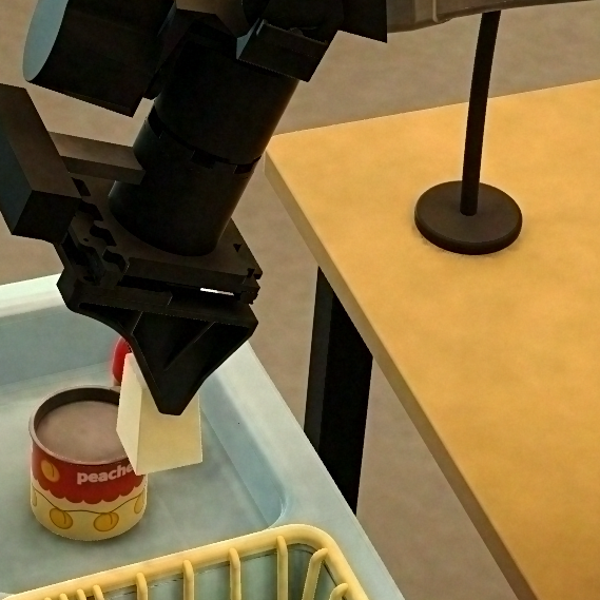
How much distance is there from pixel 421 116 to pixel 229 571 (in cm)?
57.8

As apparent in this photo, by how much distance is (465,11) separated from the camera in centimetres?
118.9

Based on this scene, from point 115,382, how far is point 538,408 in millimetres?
299

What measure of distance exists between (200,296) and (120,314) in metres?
0.042

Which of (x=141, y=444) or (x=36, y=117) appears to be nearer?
(x=36, y=117)

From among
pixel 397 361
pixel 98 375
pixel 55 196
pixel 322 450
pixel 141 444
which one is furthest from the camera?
pixel 322 450

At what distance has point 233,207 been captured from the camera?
4.105 ft

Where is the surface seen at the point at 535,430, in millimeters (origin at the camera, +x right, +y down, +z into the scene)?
(142, 79, 1602)

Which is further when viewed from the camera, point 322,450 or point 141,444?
point 322,450

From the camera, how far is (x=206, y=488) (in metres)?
1.462

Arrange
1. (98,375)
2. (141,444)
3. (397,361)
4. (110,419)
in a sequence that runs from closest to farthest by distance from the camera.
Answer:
(141,444), (110,419), (98,375), (397,361)

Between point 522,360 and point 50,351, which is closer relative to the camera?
point 50,351

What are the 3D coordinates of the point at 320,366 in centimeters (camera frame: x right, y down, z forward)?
(1.4, 4.8, 191.3)

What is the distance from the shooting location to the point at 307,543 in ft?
4.437

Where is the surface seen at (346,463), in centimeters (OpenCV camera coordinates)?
(3.4, 12.1, 196.7)

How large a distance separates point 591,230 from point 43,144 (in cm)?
63.1

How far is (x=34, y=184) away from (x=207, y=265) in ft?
0.367

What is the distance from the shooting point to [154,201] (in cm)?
123.5

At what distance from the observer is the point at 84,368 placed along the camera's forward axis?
1524 millimetres

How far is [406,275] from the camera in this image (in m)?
1.709

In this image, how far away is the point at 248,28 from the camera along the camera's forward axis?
1193mm

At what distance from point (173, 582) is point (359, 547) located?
0.097 meters

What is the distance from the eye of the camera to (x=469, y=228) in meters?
1.735
